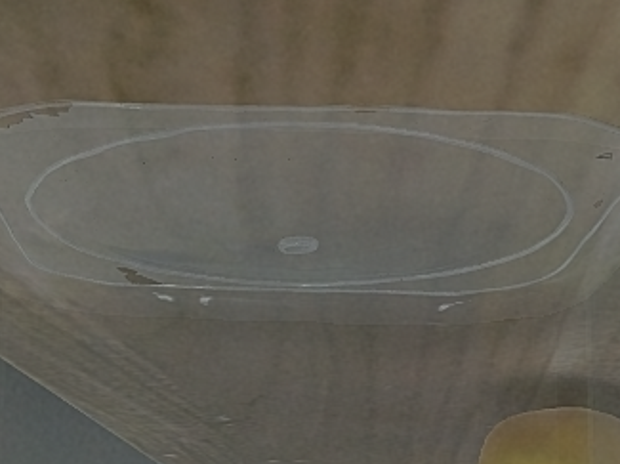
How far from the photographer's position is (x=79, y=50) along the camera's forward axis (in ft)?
0.453

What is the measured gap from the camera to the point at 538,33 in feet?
0.438

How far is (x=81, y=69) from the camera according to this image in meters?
0.142

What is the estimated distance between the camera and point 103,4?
12.8 centimetres

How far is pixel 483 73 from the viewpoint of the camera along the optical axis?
142mm

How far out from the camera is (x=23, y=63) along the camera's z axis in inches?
5.56

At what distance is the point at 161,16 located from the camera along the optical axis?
130mm
